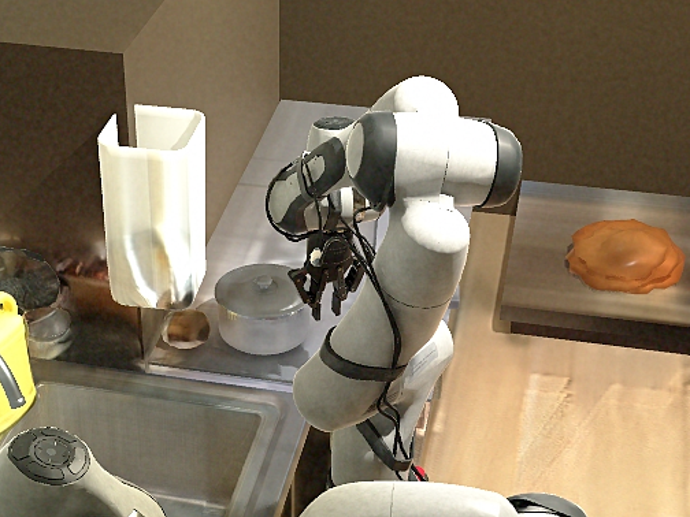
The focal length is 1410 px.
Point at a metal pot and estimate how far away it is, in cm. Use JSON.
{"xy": [249, 334], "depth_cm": 247.6}
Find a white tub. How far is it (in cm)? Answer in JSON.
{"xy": [143, 209], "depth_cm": 219.6}
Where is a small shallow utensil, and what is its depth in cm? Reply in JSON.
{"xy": [56, 326], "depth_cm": 242.7}
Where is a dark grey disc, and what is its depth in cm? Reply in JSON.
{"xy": [11, 271], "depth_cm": 239.7}
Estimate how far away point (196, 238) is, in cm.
227.1
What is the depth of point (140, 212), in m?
2.200
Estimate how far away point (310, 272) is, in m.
2.285
